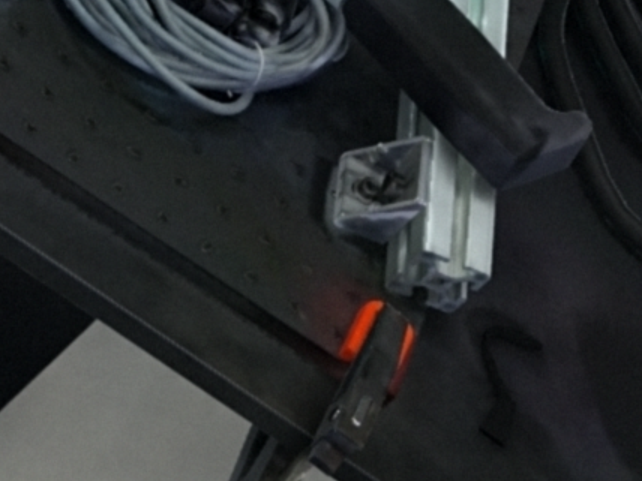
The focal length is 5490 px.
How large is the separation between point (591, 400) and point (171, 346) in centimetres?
23.9

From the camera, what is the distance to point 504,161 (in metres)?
2.62

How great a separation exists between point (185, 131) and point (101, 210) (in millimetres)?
71

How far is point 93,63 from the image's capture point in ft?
8.54

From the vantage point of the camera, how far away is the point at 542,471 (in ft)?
8.68

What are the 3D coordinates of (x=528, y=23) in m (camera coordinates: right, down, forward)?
(0.105, -0.110, 2.778)

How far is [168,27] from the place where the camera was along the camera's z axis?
2613 millimetres

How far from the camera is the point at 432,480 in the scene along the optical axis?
260.6cm

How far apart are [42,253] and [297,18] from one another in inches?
7.84

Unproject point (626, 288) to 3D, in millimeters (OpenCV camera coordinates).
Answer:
(152, 24, 2736)

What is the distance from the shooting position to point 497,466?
2632mm

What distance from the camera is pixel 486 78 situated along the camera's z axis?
263.2 cm

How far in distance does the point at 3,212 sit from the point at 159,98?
0.11 m

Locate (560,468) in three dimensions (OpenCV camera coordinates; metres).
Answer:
(0.116, 0.110, 2.654)

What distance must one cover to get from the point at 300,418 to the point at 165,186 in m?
0.13

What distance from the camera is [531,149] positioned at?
2.62 metres

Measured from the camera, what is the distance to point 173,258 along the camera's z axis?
2.58 m
